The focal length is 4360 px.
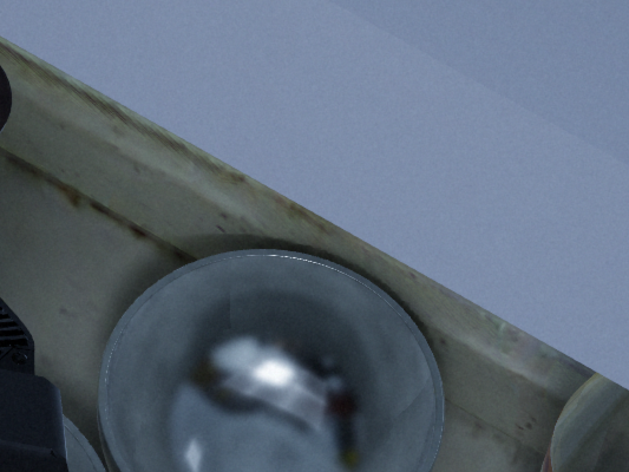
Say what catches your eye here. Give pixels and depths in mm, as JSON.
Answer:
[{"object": "grey bowl", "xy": [270, 377], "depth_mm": 1450}]

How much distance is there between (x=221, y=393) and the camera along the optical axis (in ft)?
4.749

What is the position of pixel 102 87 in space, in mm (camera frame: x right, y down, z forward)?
(-29, -21, 603)

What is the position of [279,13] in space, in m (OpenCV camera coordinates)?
(-0.005, -0.029, 0.564)

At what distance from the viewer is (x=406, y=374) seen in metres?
1.427

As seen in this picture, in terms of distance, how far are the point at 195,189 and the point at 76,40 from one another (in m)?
0.856

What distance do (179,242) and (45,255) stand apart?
0.046 m

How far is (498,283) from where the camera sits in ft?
1.922

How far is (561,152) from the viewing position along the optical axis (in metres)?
0.553

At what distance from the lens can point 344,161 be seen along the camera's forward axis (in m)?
0.583

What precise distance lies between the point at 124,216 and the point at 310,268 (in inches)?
3.50

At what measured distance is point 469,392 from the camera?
1452 millimetres

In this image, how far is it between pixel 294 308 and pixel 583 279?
871 mm

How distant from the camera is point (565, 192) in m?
0.560

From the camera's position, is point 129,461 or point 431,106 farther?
point 129,461

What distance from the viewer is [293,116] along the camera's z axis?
581 millimetres

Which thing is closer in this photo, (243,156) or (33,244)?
(243,156)
